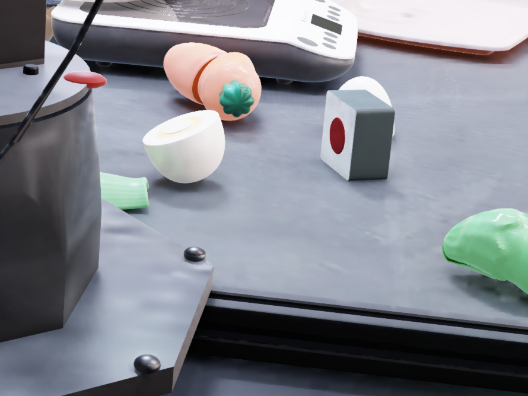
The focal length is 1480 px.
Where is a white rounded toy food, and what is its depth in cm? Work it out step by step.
Pixel: (178, 161)
Edge pixels: (150, 161), (224, 136)
Apparent span = √((224 − 150)² + (161 − 136)²) = 78 px
Physical span ≈ 3.7 cm
Depth = focal length × physical span / apparent span = 1480 × 3.7 / 78 = 70.2 cm
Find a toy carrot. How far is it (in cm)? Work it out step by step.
Pixel: (229, 94)
Edge pixels: (215, 58), (243, 117)
Apparent span = √((243 − 215)² + (117 − 58)²) = 65 px
Physical span ≈ 3.5 cm
Depth = focal length × physical span / apparent span = 1480 × 3.5 / 65 = 79.7 cm
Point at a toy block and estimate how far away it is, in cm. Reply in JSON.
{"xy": [346, 145], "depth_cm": 72.6}
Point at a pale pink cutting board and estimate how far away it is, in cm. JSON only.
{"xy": [446, 8], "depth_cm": 112.4}
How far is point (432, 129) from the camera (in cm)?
82.3
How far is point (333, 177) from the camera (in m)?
0.732
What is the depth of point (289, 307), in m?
0.530
